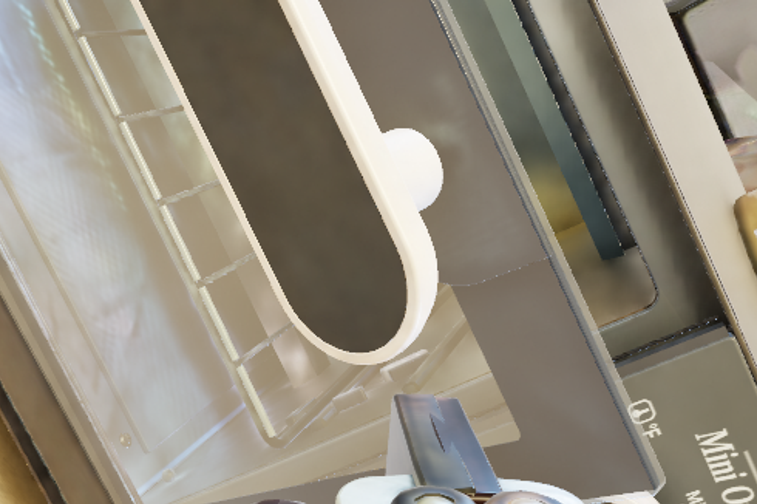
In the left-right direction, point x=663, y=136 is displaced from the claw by 6.6 centimetres to the right.
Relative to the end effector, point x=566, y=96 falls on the right.
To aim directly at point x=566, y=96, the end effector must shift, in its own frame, up.
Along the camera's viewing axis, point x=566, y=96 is 30.3 centimetres out.
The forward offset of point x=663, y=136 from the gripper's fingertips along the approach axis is 7.3 centimetres.
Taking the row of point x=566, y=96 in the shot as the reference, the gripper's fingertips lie below it.
